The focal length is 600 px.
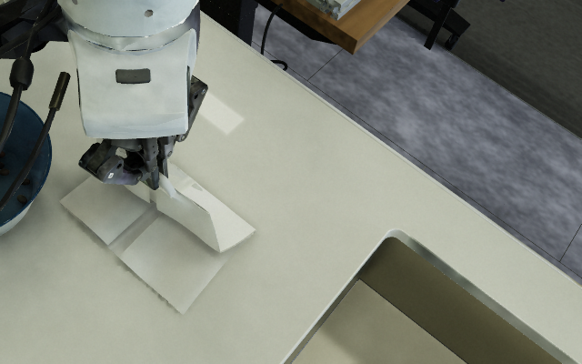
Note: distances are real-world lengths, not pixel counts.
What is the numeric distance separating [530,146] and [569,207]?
0.745 feet

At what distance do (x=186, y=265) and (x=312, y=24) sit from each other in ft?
1.884

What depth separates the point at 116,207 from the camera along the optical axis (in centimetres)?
63.3

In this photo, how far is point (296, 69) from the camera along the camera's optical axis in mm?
1925

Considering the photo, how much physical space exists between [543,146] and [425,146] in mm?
399

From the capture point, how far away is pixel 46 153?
595 millimetres

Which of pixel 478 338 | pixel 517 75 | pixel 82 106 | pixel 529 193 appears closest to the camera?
pixel 82 106

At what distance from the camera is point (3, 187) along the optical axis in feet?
2.065

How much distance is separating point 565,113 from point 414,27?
0.584 metres

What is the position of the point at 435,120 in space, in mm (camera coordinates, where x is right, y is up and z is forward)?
(455, 194, 1904)

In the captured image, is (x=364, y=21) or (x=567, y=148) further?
(x=567, y=148)

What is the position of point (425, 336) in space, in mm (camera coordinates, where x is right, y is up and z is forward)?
(176, -202, 792)

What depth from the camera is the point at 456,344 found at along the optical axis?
768 mm

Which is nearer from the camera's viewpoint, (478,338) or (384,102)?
(478,338)

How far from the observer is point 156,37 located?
14.48 inches

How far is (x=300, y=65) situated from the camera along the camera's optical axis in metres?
1.938

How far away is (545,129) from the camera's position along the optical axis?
76.97 inches
